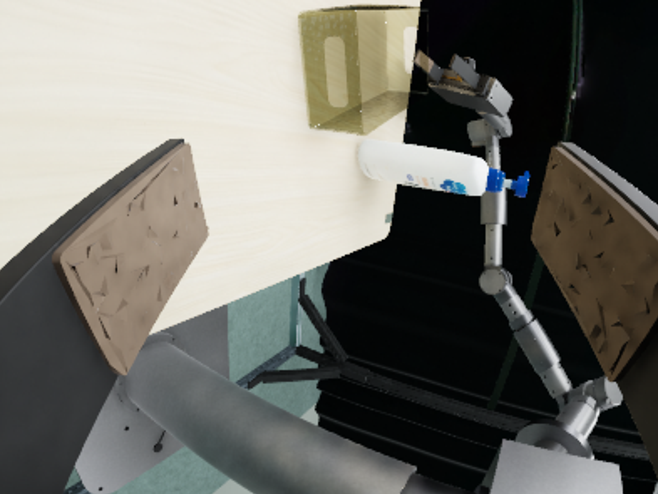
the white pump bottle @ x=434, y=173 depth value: 21in.
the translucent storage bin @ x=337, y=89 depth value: 19in.
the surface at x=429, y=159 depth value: 21in.
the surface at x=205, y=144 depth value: 13in.
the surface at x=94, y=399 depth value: 2in.
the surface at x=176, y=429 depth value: 22in.
